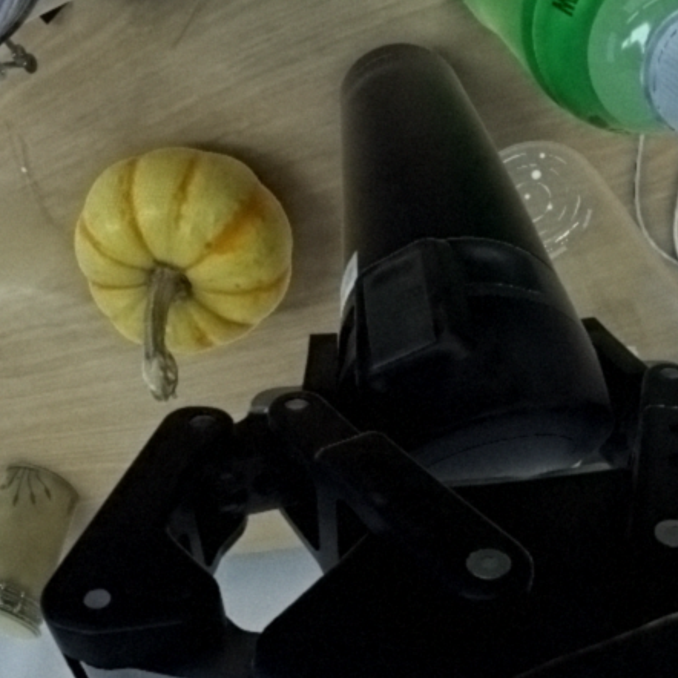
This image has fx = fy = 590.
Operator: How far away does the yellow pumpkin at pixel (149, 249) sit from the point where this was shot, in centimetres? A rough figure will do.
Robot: 29
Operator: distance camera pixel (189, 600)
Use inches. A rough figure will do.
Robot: 3
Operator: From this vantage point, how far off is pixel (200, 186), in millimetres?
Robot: 279
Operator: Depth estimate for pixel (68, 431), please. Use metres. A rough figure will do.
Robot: 0.51
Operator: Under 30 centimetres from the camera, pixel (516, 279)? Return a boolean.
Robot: True
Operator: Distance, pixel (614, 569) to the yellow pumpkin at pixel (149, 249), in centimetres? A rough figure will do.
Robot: 27
